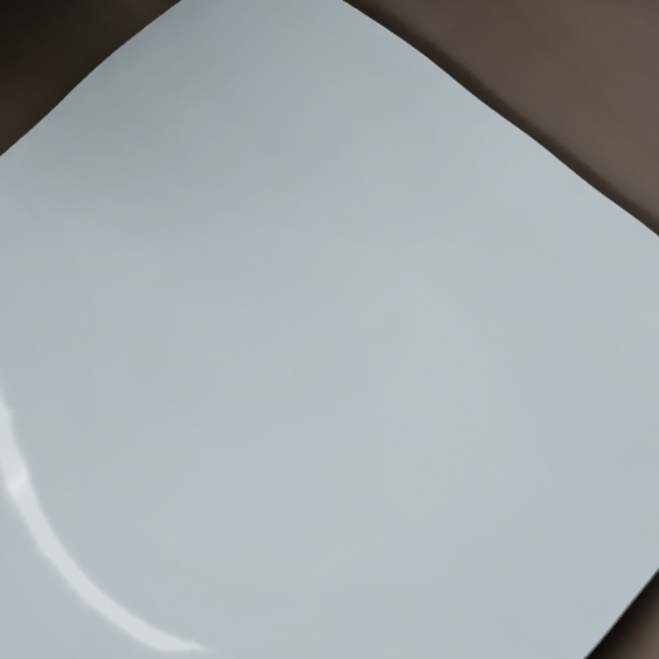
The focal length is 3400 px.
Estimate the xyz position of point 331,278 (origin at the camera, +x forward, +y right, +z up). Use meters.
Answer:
(0.912, 0.000, 0.014)

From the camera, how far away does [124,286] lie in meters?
0.91

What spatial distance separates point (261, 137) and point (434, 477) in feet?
0.35

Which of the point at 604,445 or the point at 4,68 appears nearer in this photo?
the point at 604,445

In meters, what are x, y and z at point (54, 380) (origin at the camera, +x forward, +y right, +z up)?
(0.900, -0.073, -0.013)

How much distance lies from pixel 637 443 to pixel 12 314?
16.9 cm

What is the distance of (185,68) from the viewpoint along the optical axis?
3.035 feet

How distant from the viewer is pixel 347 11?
92.7 centimetres

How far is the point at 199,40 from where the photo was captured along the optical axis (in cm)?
92.6

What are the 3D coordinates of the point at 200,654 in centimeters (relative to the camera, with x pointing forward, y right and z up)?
(86.6, -3.3, -8.3)

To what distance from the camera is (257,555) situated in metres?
0.88

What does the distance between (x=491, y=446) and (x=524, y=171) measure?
0.08 meters

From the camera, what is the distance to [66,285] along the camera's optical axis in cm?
90.9

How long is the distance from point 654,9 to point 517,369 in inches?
4.74

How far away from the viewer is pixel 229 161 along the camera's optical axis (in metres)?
0.92

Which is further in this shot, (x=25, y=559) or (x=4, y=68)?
(x=4, y=68)

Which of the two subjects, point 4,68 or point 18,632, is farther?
point 4,68

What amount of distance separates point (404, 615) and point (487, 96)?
0.16m

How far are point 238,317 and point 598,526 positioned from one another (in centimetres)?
11.3

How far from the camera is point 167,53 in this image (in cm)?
92.5

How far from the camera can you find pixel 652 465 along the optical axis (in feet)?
2.88
